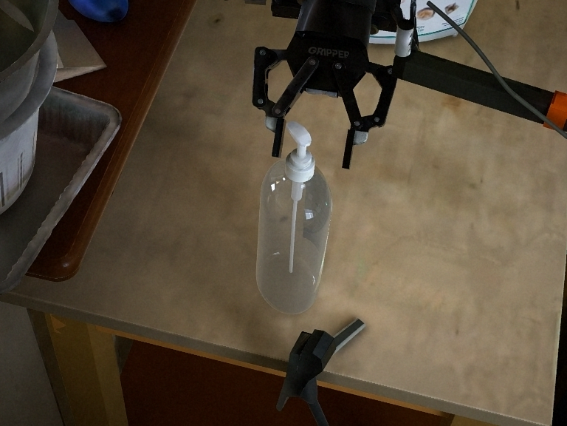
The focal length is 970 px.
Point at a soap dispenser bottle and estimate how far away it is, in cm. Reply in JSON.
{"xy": [281, 225], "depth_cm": 97.1}
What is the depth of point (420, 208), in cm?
120.8
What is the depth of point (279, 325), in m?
1.098
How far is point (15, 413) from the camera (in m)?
1.380
